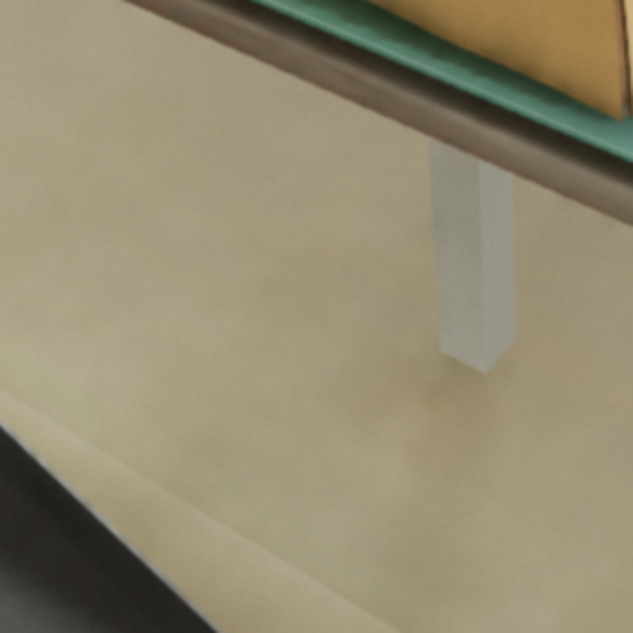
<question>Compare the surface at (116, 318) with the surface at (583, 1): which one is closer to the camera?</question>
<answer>the surface at (583, 1)</answer>
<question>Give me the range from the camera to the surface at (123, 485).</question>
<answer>~4.2 ft</answer>
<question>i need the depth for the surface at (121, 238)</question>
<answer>~4.8 ft</answer>
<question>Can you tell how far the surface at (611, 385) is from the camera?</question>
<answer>~4.3 ft</answer>
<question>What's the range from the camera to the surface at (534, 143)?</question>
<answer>~1.5 ft</answer>
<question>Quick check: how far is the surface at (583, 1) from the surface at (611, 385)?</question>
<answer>~3.0 ft</answer>
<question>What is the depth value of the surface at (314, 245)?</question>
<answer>~4.7 ft</answer>
